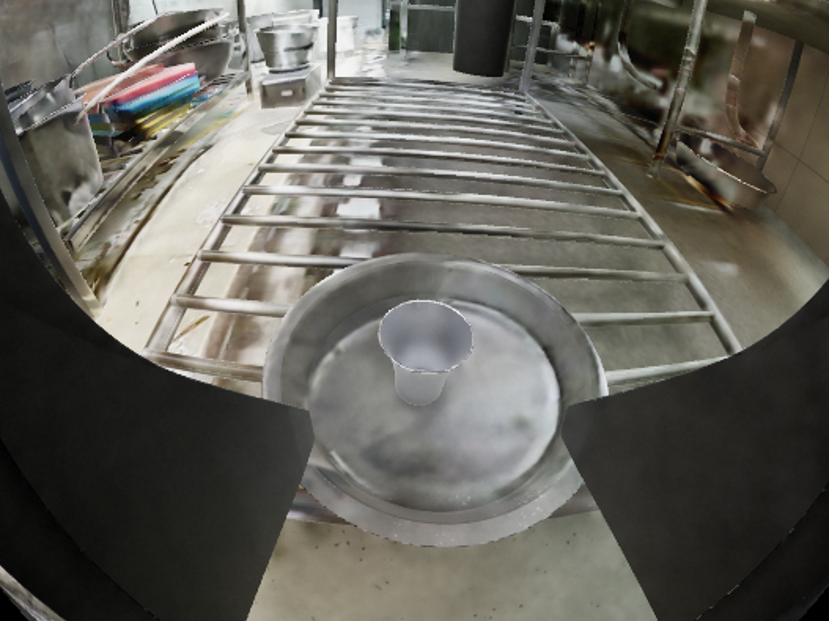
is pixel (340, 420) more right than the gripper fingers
no

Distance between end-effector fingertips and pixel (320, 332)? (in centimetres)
22.8 centimetres

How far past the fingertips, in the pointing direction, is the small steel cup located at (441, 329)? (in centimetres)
16.2 centimetres

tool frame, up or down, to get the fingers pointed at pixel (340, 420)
down

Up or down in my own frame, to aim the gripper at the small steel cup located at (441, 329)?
down

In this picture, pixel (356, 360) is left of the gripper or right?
left

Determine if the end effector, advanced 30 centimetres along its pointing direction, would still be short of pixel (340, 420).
no

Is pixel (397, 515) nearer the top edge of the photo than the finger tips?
no

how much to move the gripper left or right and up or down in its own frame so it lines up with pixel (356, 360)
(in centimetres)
5.6 centimetres left and 9.1 centimetres down

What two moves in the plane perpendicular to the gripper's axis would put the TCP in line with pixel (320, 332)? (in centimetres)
8.9 centimetres left and 7.2 centimetres down

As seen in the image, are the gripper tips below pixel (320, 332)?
yes

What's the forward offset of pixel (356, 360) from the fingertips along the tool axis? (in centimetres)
18.5 centimetres

